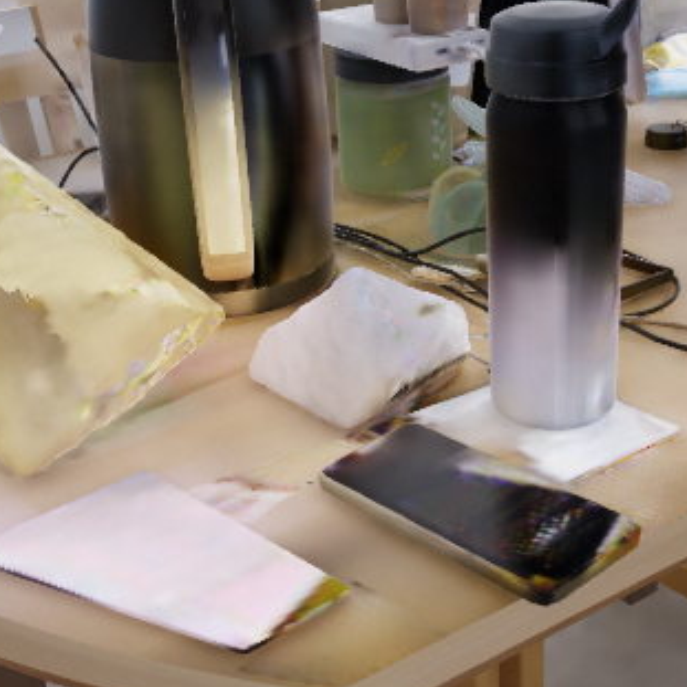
Estimate how far from the lens the pink notebook located at <164, 553> is.
=> 63.6 cm
How far away from the viewer does the gradient water bottle located at <564, 365> sit?
=> 70.5 cm
Verify: the electric kettle located at <182, 138> has smaller depth from the camera than the green jar located at <374, 162>. (yes/no)
=> yes
